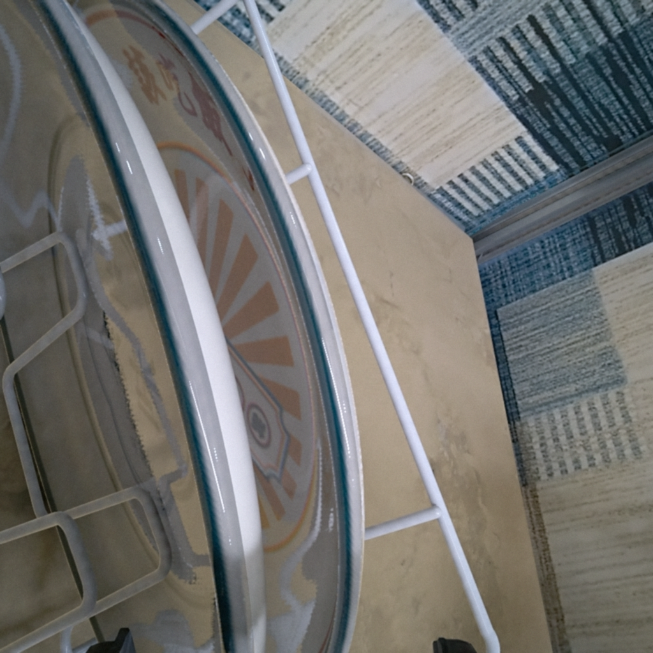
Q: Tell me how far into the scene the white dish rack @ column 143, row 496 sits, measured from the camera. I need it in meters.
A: around 0.182 meters
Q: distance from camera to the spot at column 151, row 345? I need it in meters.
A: around 0.155 meters
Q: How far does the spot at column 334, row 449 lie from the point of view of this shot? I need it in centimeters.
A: around 10.8 centimeters
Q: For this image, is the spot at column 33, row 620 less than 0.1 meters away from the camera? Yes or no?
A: no
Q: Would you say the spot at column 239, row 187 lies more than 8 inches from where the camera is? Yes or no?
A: no
